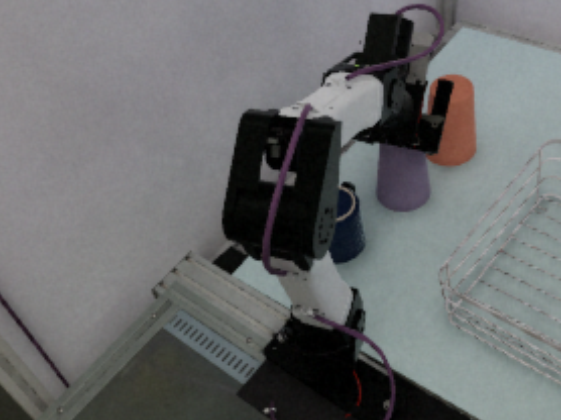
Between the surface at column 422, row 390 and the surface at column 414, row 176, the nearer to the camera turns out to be the surface at column 422, row 390.
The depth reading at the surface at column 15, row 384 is 96.0 centimeters.
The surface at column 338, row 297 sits 82.3 centimeters from the camera.
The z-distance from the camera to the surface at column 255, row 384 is 97.5 centimeters.
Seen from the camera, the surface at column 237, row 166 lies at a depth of 65.7 centimeters.
